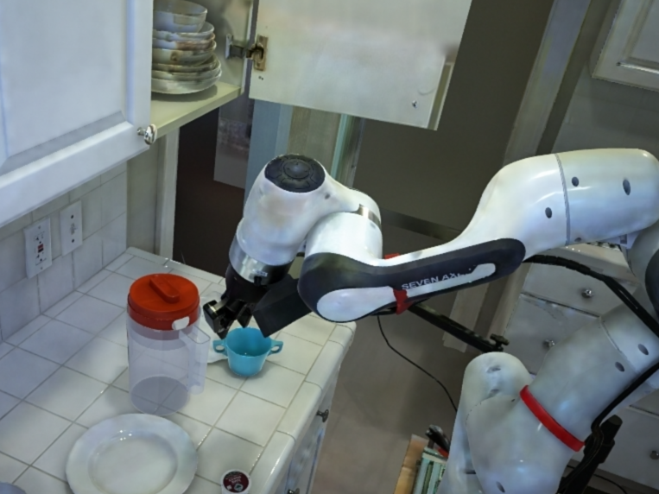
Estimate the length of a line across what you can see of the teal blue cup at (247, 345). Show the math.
Physical size: about 9.8 cm
Edges: (232, 329), (263, 362)
Size in pixels = sqrt((263 - 232)^2 + (362 - 329)^2) = 45 px
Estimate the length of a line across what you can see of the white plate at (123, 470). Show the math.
Physical size: about 21.0 cm
Edges: (65, 465), (196, 465)
Size in pixels = 196 - 65 = 131 px
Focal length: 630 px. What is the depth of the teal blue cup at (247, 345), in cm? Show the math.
Depth = focal length * physical size / size in pixels = 630 * 9.8 / 45 = 137.2 cm
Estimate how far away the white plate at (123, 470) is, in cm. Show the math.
Depth = focal length * physical size / size in pixels = 630 * 21.0 / 131 = 101.0 cm
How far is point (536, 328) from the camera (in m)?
2.19
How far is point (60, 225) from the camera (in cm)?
134.8
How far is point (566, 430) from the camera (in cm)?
80.0
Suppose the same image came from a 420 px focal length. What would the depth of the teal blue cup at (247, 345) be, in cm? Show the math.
Depth = focal length * physical size / size in pixels = 420 * 9.8 / 45 = 91.5 cm
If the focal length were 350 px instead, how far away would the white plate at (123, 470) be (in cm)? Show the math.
Depth = focal length * physical size / size in pixels = 350 * 21.0 / 131 = 56.1 cm
